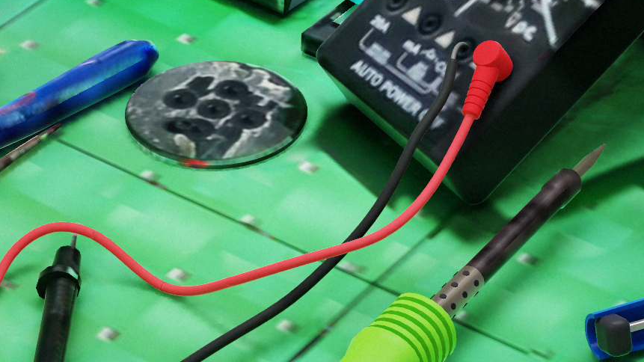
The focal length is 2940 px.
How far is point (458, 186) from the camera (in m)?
1.071
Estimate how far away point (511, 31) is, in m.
1.079
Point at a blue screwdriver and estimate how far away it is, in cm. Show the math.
Pixel: (13, 126)
Opposite edges: (30, 91), (48, 126)
Span in the image = sqrt((48 - 30)^2 + (126 - 91)^2) = 39 px
Physical span: about 1.5 cm
Distance = focal length * physical span / span in the image = 2940 * 1.5 / 39 = 113.1 cm
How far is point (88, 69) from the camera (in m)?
1.130
